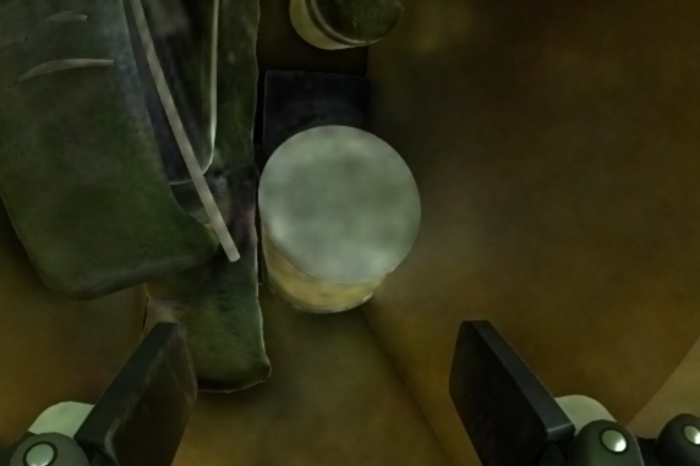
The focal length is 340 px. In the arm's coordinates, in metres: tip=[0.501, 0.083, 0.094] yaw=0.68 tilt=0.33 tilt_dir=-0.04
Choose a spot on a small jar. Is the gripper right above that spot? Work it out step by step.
Small jar: at (349, 3)
Spot straight below the gripper: (289, 259)
Offset right in the picture: about 0.046 m
Offset up in the picture: about 0.098 m
Picture right, in the arm's axes = (cos(yaw), sin(yaw)) = (cos(0.68), sin(0.68)) = (0.778, 0.629)
Picture up, in the arm's axes = (-sin(yaw), cos(yaw)) = (-0.629, 0.778)
Move = offset right * picture right + offset up * picture up = 0.046 * (0.778, 0.629) + 0.098 * (-0.629, 0.778) = (-0.026, 0.105) m
Target = tip + move = (0.501, 0.083) + (-0.026, 0.105) = (0.475, 0.188) m
Length of the move = sqrt((-0.026)^2 + 0.105^2) = 0.108 m
Lined up (within 0.02 m)? 0.108 >= 0.02, so no
